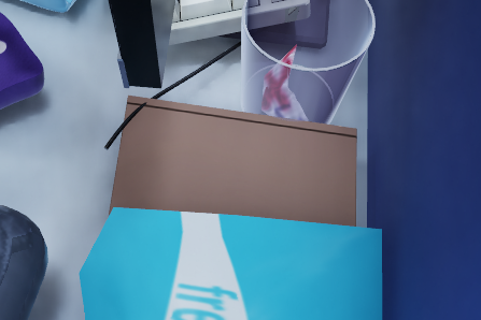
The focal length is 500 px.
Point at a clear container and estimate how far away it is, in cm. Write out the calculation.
Position in the image: (325, 72)
Opposite edges: (241, 40), (366, 50)
Size in the image = √((366 - 241)² + (50 - 40)²) = 125 px
True size ≈ 7.4 cm
Distance from the camera = focal length × true size / size in the image = 500 × 7.4 / 125 = 29.6 cm
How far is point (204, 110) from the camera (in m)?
0.340
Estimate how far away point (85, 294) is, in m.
0.264
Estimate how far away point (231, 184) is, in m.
0.317
